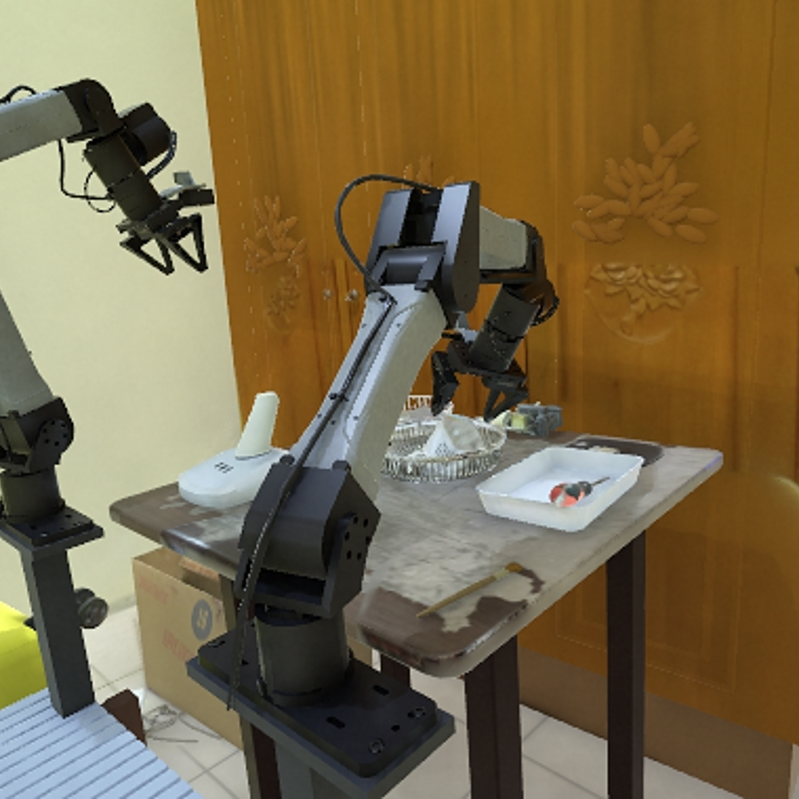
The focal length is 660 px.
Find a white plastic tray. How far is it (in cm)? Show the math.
Location: (509, 490)
Endpoints: (486, 479), (622, 495)
Size in the image = √((622 - 486)² + (495 - 479)²) = 137 px
Real size ≈ 17.2 cm
Depth = focal length · real size / size in the image = 660 · 17.2 / 137 = 82.9 cm
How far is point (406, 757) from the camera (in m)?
0.41
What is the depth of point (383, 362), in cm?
52.5
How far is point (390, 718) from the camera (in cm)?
42.6
